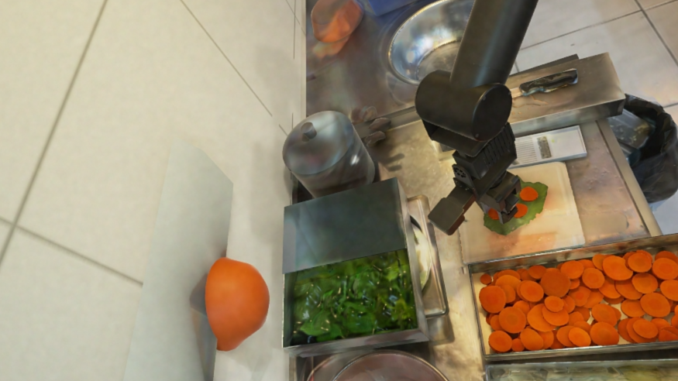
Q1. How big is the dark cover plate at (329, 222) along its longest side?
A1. 246 millimetres

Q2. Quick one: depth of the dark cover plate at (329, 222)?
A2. 851 millimetres

